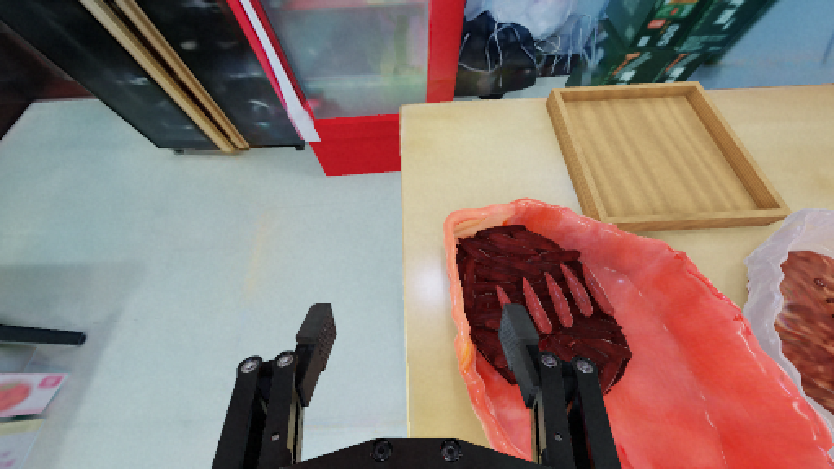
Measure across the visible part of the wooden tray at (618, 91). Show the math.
True size ≈ 18.0 cm
Endpoints: (560, 95), (691, 88)
Size in the image = √((691 − 560)² + (95 − 88)²) = 131 px
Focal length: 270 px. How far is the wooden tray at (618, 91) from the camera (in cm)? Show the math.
Distance = focal length × true size / size in the image = 270 × 18.0 / 131 = 37.1 cm
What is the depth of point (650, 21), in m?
1.035
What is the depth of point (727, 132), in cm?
33.7
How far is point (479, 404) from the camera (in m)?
0.192
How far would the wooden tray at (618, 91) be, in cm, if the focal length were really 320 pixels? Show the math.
Distance = focal length × true size / size in the image = 320 × 18.0 / 131 = 44.0 cm
